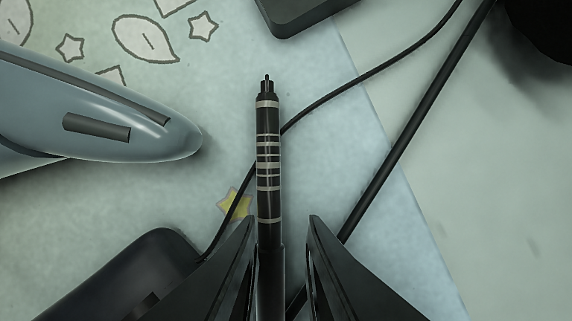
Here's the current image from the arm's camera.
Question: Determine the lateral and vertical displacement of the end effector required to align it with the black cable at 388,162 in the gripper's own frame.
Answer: To center the black cable at 388,162 on the tool axis, the gripper moves 0.057 m right and 0.019 m up.

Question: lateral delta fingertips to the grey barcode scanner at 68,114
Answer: For the grey barcode scanner at 68,114: 0.076 m left.

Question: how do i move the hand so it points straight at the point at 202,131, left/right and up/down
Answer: You'd go 0.044 m left and 0.030 m up.

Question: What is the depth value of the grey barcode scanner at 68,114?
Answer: Maybe 0.076 m.

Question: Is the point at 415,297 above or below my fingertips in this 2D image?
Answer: In the 2D image, the point at 415,297 is below the fingertips.

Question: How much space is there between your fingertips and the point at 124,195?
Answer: It measures 0.096 m.

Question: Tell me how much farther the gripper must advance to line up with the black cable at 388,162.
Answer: 0.025 m forward.

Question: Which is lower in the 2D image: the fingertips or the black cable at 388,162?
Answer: The fingertips are lower in the 2D image.

